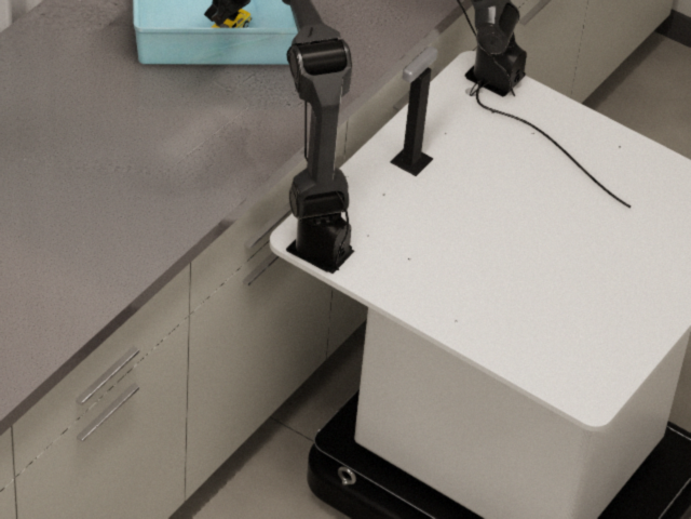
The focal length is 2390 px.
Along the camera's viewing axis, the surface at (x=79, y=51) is 14.8 feet out.
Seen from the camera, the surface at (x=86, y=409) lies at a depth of 13.7 feet.
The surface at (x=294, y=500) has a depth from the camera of 16.0 feet.
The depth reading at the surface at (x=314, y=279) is 15.6 feet.
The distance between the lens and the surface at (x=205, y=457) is 15.5 feet.
